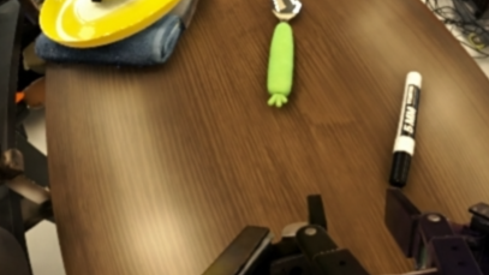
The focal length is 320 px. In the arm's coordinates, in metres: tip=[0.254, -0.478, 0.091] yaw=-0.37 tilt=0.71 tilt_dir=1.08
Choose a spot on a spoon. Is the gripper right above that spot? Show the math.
Spoon: at (282, 45)
Where the gripper would land: (329, 230)
Offset right in the image ~ -0.027 m
Offset up in the image ~ 0.160 m
Image right, in the arm's axes = (cos(yaw), sin(yaw)) = (cos(-0.37), sin(-0.37)) = (0.932, -0.362)
Image up, in the arm's axes = (-sin(yaw), cos(yaw)) = (0.362, 0.932)
Move = offset right * image right + offset up * image up = -0.027 * (0.932, -0.362) + 0.160 * (0.362, 0.932) = (0.033, 0.159) m
Target = tip + move = (0.254, -0.478) + (0.033, 0.159) = (0.287, -0.319) m
Distance to move = sqrt(0.033**2 + 0.159**2) = 0.162 m
Lined up (within 0.02 m)? 0.162 >= 0.02, so no
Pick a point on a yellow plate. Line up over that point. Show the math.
Yellow plate: at (115, 17)
Where the gripper would land: (329, 230)
Offset right in the image ~ -0.193 m
Offset up in the image ~ 0.204 m
Image right, in the arm's axes = (cos(yaw), sin(yaw)) = (cos(-0.37), sin(-0.37)) = (0.932, -0.362)
Image up, in the arm's axes = (-sin(yaw), cos(yaw)) = (0.362, 0.932)
Move = offset right * image right + offset up * image up = -0.193 * (0.932, -0.362) + 0.204 * (0.362, 0.932) = (-0.106, 0.260) m
Target = tip + move = (0.254, -0.478) + (-0.106, 0.260) = (0.148, -0.218) m
Distance to move = sqrt((-0.106)**2 + 0.260**2) = 0.281 m
Already lined up (within 0.02 m)? 0.281 >= 0.02, so no
